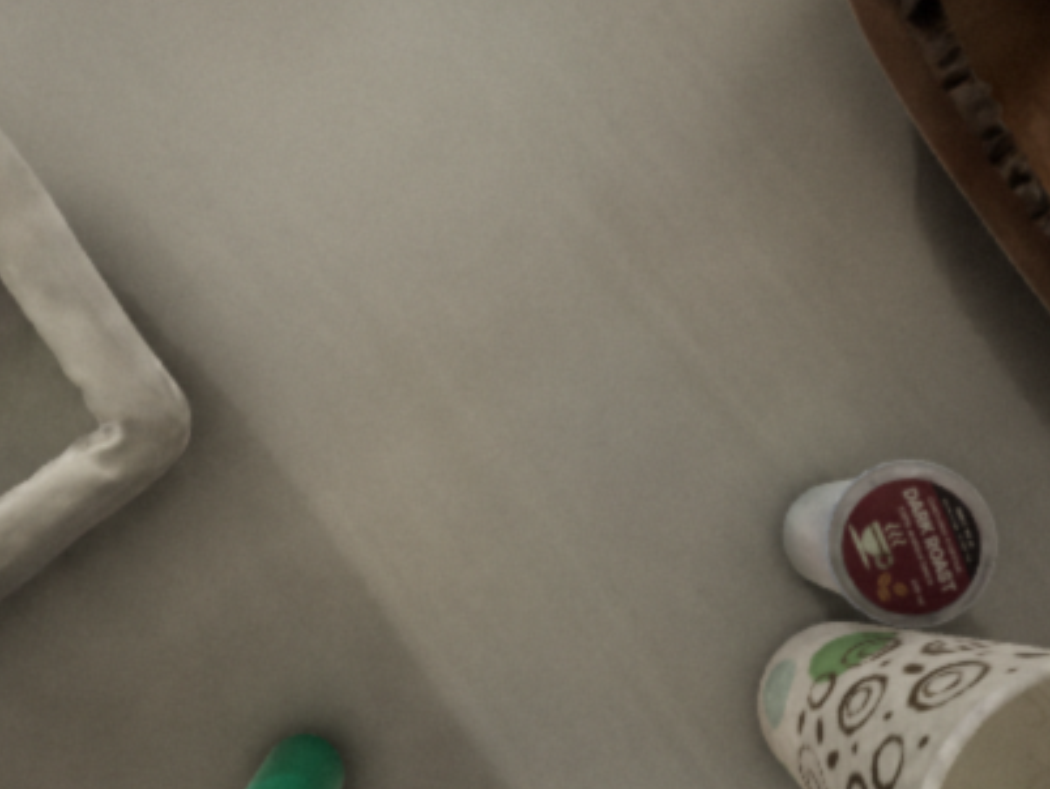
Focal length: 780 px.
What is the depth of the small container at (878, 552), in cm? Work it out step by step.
Actual span ≈ 5.0 cm
Edge pixels: (851, 605), (939, 465)
Span in pixels = sqrt((939 - 851)^2 + (605 - 465)^2) = 165 px
Depth = focal length * actual span / span in pixels = 780 * 5.0 / 165 = 23.6 cm
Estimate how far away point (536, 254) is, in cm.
28.3
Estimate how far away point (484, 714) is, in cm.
27.7
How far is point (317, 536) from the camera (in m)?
0.281
